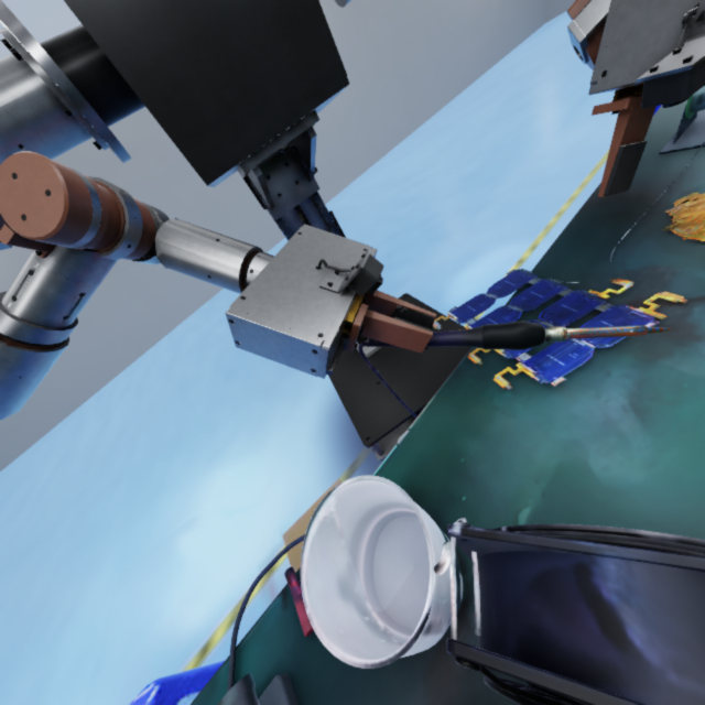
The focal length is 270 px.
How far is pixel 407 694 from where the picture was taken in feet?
0.548

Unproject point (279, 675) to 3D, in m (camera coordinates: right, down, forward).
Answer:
(-0.053, 0.235, 0.195)

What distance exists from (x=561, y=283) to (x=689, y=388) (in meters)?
0.163

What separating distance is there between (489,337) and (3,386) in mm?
435

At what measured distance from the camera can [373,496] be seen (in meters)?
0.205

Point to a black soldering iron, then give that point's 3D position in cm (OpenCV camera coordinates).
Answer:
(503, 338), at (12.4, -1.1, 22.0)

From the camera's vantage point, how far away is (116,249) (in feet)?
0.730

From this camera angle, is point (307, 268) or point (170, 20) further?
point (170, 20)

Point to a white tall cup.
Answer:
(365,576)

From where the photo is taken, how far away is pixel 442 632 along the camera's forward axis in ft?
0.478

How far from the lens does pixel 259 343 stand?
0.709 ft

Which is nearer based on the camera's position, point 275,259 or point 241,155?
point 275,259

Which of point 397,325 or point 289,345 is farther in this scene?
point 397,325

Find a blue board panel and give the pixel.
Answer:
(557, 316)

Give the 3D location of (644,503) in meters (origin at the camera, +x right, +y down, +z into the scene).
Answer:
(0.188, 0.097, 0.173)

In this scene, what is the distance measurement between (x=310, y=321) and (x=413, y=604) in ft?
0.716

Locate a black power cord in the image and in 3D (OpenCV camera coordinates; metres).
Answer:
[236, 629], at (-0.101, 0.240, 0.233)

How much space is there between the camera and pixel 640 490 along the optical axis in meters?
0.177

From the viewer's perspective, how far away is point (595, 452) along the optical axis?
0.202 metres

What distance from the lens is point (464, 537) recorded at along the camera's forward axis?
11.0 cm

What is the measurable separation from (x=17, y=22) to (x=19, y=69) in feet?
0.175
